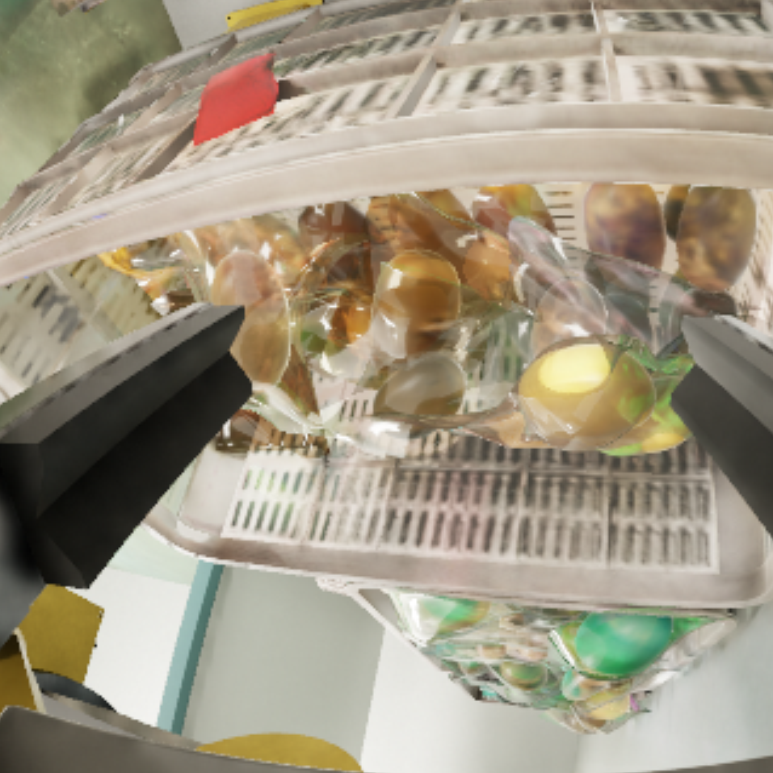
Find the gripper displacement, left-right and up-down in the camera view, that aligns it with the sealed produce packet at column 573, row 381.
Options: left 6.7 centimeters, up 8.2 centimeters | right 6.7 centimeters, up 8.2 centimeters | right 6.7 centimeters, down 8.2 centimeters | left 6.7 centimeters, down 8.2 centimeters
right 6.7 centimeters, down 8.2 centimeters
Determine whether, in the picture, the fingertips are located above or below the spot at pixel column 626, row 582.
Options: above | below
above
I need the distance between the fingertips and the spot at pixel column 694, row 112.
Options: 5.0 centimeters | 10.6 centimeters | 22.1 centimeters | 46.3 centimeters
10.6 centimeters
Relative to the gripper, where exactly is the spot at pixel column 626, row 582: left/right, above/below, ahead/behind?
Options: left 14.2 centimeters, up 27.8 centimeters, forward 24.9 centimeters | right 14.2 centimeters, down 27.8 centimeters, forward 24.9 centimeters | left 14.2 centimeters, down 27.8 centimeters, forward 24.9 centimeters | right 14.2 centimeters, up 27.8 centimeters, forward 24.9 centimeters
right 14.2 centimeters, down 27.8 centimeters, forward 24.9 centimeters
